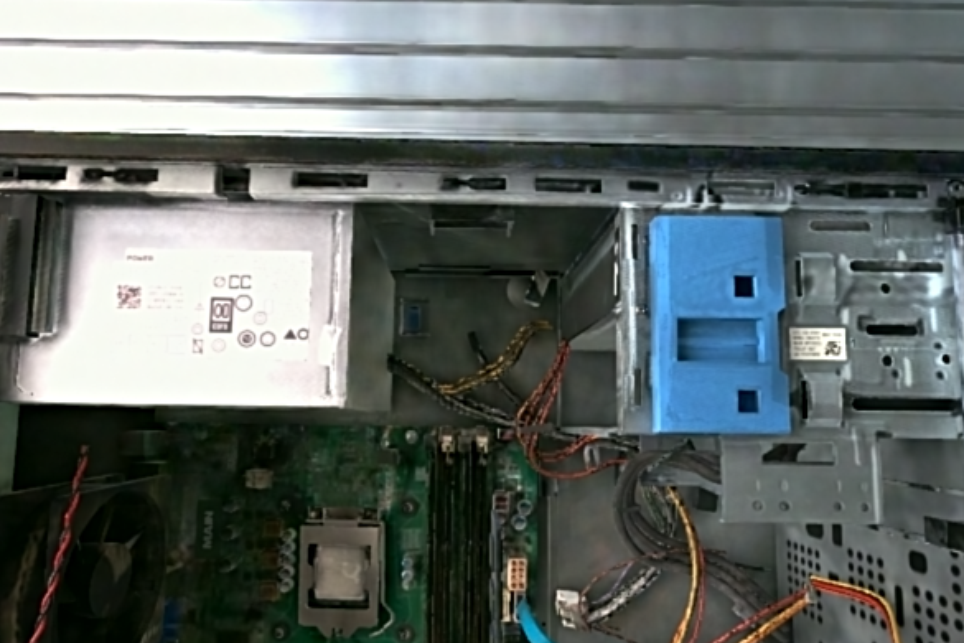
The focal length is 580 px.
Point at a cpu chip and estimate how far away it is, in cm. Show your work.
Pixel: (333, 566)
Edge pixels: (339, 601), (341, 544)
Size in the image = √((341 − 339)² + (601 − 544)²) = 57 px
Actual size ≈ 3.3 cm
Distance from the camera = focal length × actual size / size in the image = 580 × 3.3 / 57 = 33.6 cm
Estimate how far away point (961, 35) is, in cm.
41.1
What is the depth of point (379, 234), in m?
0.306
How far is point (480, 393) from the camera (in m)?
0.375
